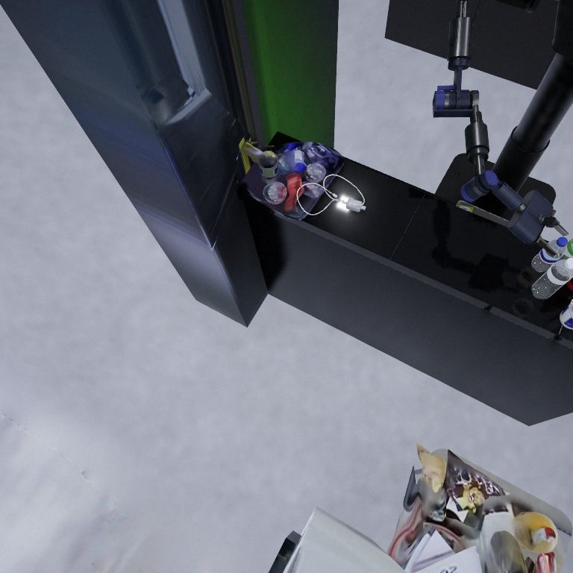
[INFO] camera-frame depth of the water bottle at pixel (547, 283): 1.59 meters
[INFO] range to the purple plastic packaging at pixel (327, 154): 1.94 meters
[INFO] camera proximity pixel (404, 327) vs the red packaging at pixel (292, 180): the red packaging at pixel (292, 180)
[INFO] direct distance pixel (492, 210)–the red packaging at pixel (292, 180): 1.21 meters
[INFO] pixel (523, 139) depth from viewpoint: 2.06 meters
